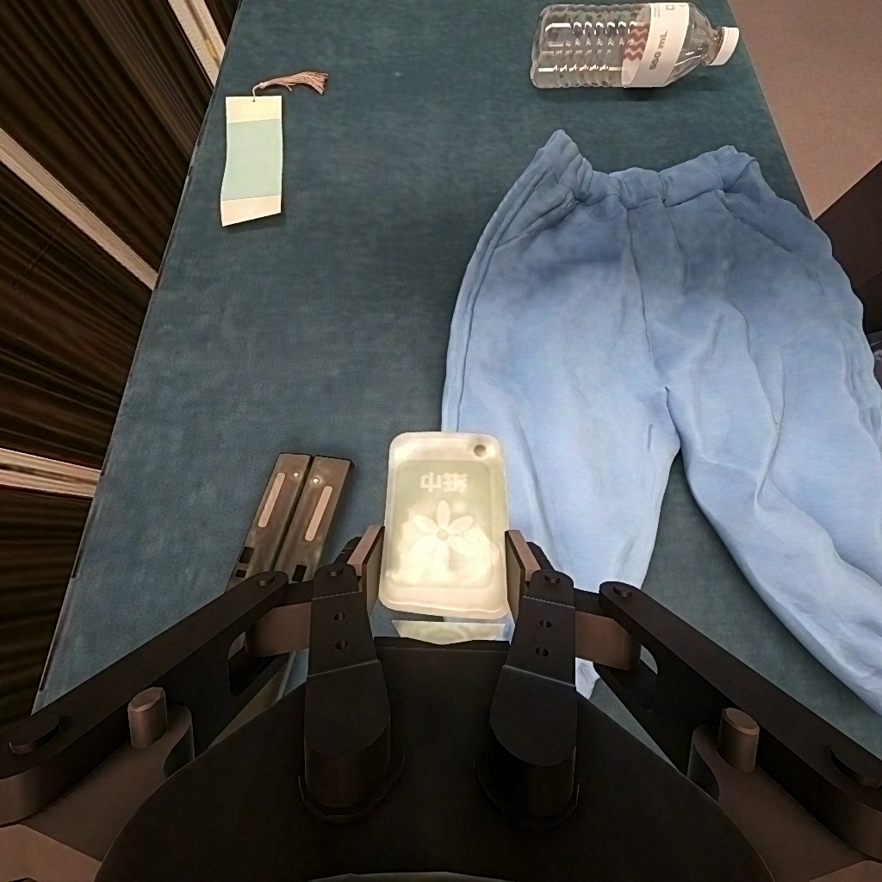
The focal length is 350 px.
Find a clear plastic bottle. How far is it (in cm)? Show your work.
Pixel: (602, 33)
Opposite edges: (532, 46), (721, 43)
Size in the image = sqrt((721 - 532)**2 + (46 - 43)**2) = 189 px
Physical size ~ 21.2 cm
Distance = focal length * physical size / size in the image = 350 * 21.2 / 189 = 39.3 cm
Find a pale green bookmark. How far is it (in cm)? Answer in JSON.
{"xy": [255, 165], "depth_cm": 40.7}
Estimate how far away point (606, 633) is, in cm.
9.4
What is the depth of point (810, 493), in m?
0.274
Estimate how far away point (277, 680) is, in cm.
24.1
